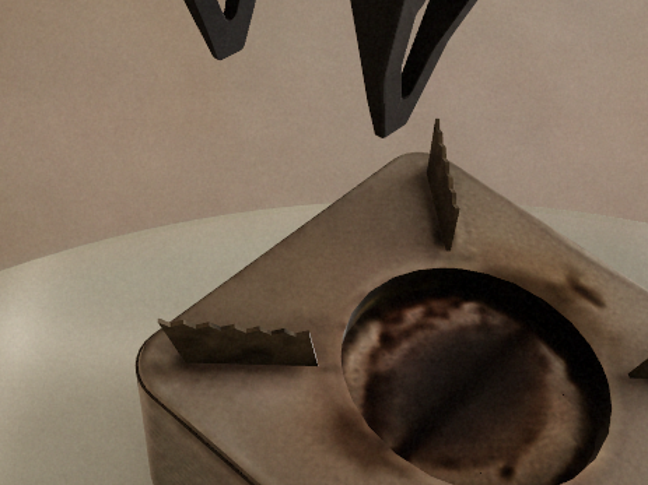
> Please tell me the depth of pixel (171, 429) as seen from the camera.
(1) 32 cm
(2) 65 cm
1
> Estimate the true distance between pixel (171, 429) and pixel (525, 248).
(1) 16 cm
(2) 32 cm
1
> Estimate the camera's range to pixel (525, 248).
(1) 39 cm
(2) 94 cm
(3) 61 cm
1
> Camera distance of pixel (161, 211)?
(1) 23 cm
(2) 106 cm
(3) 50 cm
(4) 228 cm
3
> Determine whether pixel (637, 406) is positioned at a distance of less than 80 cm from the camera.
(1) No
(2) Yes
2
